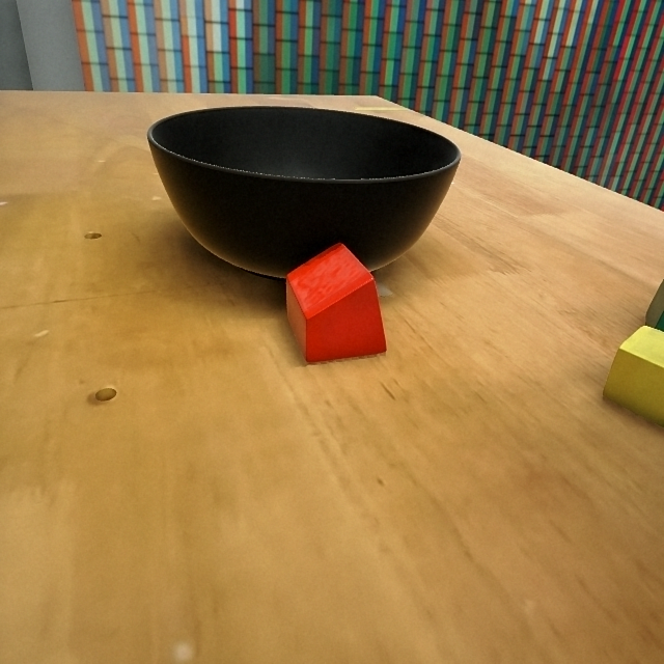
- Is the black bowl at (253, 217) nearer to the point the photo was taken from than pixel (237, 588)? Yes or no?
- No.
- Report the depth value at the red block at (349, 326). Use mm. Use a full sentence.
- The red block at (349, 326) sits 219 millimeters from the camera.
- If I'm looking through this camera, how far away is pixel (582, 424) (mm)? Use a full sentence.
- The camera is separated from pixel (582, 424) by 203 millimeters.
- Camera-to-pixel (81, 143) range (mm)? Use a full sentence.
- In this image, the depth of pixel (81, 143) is roughly 493 millimeters.
